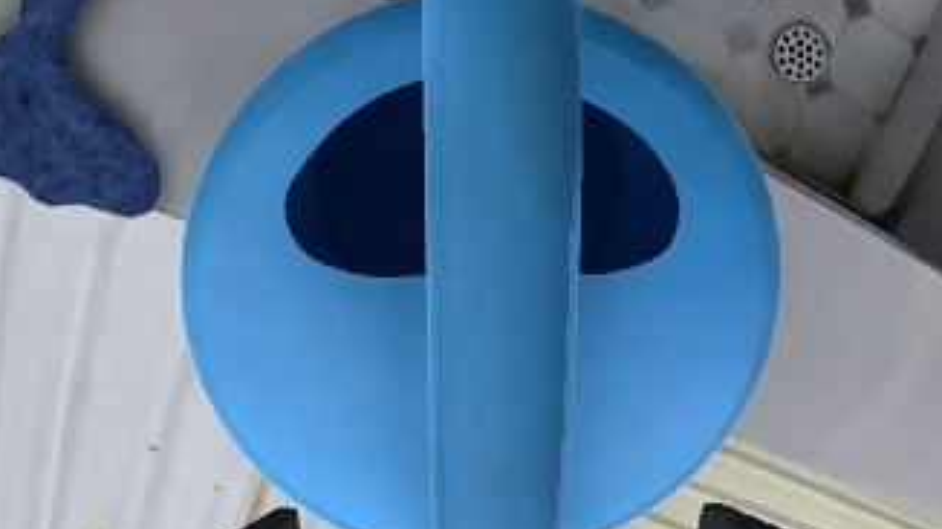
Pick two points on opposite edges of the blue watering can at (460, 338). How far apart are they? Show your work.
True size ~ 12.4 cm
Edges: (185, 225), (719, 445)
Apparent size = sqrt((719 - 185)**2 + (445 - 225)**2) = 578 px
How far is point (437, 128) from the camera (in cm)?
10.3
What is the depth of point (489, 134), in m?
0.101
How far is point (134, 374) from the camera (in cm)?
139.7
